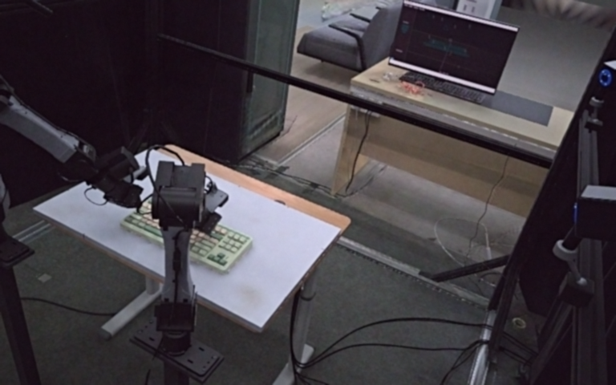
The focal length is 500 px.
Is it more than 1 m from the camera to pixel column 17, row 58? Yes.
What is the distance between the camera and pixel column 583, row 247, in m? 1.08 m.
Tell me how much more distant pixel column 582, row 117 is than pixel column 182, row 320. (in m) 0.68 m.
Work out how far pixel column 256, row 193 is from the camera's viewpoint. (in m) 1.73 m.
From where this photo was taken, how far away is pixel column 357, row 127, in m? 2.78 m.
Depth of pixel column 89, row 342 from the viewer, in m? 1.95 m.
